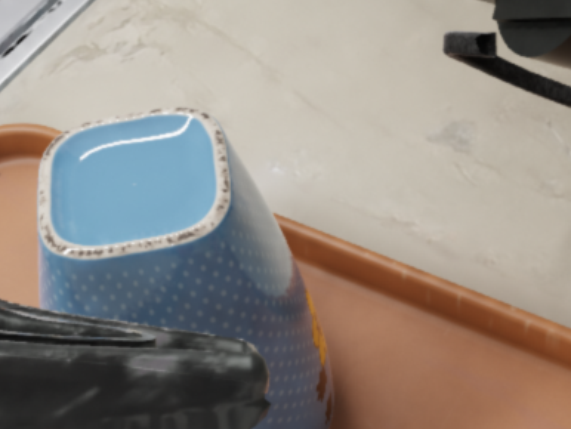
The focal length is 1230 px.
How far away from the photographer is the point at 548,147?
0.447m

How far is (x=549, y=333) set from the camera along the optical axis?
376mm

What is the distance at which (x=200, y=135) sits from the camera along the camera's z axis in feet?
1.040

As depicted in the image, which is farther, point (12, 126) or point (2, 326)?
point (12, 126)

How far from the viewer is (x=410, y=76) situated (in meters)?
0.480

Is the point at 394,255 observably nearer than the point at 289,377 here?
No

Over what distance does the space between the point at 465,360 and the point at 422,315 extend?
22 millimetres

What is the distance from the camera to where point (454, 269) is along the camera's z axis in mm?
415

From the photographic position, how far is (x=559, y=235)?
0.419m

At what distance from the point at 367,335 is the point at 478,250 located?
0.171ft

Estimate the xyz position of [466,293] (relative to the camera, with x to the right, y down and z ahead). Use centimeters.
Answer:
(5.7, 2.5, 38.8)

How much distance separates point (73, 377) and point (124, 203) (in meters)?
0.179

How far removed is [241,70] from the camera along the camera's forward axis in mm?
494

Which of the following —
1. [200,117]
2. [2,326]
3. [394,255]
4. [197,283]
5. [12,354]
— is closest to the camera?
[12,354]

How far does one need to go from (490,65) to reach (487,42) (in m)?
0.036

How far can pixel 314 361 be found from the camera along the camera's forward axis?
34.9cm

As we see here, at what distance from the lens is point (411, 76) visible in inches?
18.91

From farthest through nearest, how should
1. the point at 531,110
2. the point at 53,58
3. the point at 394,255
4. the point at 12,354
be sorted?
the point at 53,58, the point at 531,110, the point at 394,255, the point at 12,354

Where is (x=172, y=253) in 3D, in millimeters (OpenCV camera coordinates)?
(-27, 9, 293)

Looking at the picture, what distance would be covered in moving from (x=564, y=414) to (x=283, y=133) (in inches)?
6.19

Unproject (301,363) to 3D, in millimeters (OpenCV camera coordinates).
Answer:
(4, 41, 339)

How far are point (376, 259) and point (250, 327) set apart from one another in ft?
0.317

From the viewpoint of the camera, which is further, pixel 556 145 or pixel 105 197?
pixel 556 145
